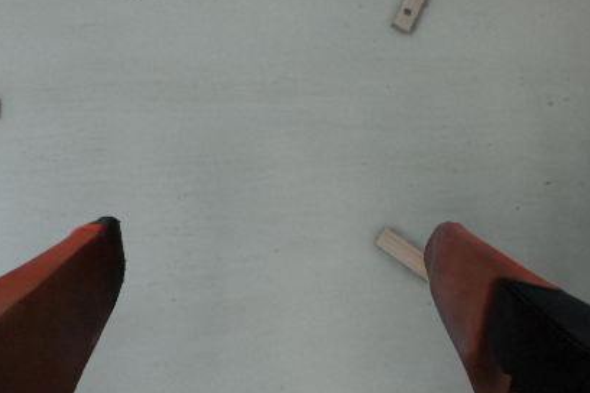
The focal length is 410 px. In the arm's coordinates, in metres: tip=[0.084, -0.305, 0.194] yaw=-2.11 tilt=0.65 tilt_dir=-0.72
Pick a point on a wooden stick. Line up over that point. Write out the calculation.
Wooden stick: at (409, 3)
Going straight down, the gripper lands at: (236, 250)
Error right in the picture ~ 0.153 m
Error up in the picture ~ 0.233 m
Picture right, in the arm's axes = (cos(yaw), sin(yaw)) = (cos(-2.11), sin(-2.11)) = (-0.513, -0.858)
Picture up, in the arm's axes = (-sin(yaw), cos(yaw)) = (0.858, -0.513)
Move = error right * picture right + error up * picture up = 0.153 * (-0.513, -0.858) + 0.233 * (0.858, -0.513) = (0.121, -0.251) m
New position = tip + move = (0.084, -0.305) + (0.121, -0.251) = (0.205, -0.556) m
Distance to move = sqrt(0.121**2 + (-0.251)**2) = 0.279 m
Lined up before moving (within 0.02 m)? 0.279 >= 0.02, so no
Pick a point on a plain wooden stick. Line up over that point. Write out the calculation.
Plain wooden stick: at (391, 243)
Going straight down, the gripper lands at: (236, 250)
Error right in the picture ~ 0.125 m
Error up in the picture ~ 0.009 m
Picture right, in the arm's axes = (cos(yaw), sin(yaw)) = (cos(-2.11), sin(-2.11)) = (-0.513, -0.858)
Picture up, in the arm's axes = (-sin(yaw), cos(yaw)) = (0.858, -0.513)
Move = error right * picture right + error up * picture up = 0.125 * (-0.513, -0.858) + 0.009 * (0.858, -0.513) = (-0.056, -0.112) m
New position = tip + move = (0.084, -0.305) + (-0.056, -0.112) = (0.028, -0.417) m
Distance to move = sqrt((-0.056)**2 + (-0.112)**2) = 0.125 m
Lined up before moving (within 0.02 m)? 0.125 >= 0.02, so no
